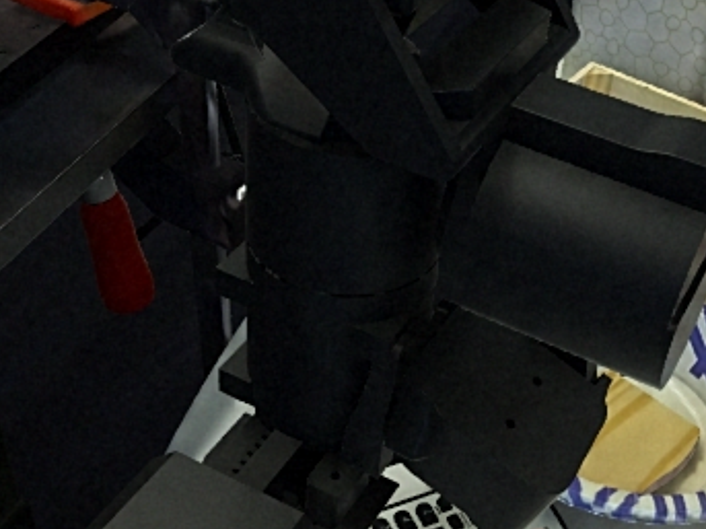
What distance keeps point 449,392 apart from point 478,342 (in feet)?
0.074

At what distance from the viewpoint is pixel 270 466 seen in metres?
0.342

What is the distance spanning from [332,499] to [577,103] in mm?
146

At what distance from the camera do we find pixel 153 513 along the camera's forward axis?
0.320m

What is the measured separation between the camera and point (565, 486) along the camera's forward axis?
318mm

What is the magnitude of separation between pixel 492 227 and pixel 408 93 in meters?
0.043

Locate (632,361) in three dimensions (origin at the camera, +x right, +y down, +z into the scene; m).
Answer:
(0.067, 0.023, 0.265)

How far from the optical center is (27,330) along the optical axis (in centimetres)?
166.6

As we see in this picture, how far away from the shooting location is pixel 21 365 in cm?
161.2

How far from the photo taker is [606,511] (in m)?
0.457

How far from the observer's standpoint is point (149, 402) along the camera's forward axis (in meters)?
1.564

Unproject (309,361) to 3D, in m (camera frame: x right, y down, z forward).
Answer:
(-0.012, 0.028, 0.327)

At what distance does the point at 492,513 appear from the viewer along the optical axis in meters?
0.329

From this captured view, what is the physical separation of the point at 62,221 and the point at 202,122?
1.417 meters

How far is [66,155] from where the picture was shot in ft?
1.457

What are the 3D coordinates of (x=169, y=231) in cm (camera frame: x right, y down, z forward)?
(-28.8, -5.2, 184.9)
